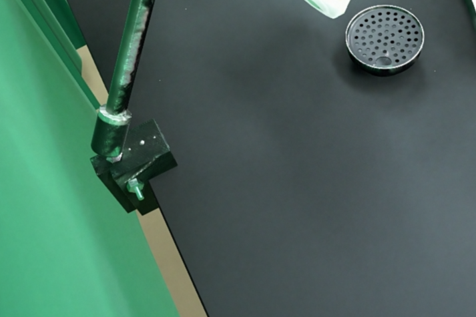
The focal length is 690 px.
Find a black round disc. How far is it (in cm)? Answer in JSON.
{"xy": [380, 51], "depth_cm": 77.3}
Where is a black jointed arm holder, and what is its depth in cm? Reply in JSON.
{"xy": [111, 135], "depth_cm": 68.4}
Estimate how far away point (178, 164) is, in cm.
76.6
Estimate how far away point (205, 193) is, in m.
0.748
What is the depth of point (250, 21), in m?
0.847
